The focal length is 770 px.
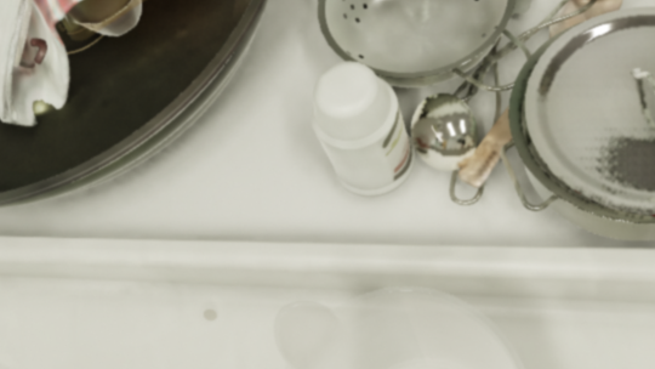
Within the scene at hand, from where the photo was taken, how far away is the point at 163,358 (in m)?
0.368

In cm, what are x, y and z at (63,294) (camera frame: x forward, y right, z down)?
(39.5, -13.7, 5.7)

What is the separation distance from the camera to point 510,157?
37.7 cm

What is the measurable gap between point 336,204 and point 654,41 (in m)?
0.161

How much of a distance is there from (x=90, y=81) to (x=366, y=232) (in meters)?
0.198

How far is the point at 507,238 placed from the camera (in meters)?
0.361

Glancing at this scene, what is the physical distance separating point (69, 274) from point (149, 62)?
13.6 cm

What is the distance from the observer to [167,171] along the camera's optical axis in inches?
16.50

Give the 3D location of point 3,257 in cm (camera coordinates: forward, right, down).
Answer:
(38.5, -16.6, 3.8)

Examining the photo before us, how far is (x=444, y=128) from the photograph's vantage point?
0.362 metres

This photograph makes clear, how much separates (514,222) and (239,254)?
0.417ft

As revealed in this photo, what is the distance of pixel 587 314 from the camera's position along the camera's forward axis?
0.333 metres

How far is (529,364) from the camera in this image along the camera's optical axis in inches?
13.02

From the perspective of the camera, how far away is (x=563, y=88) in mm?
345
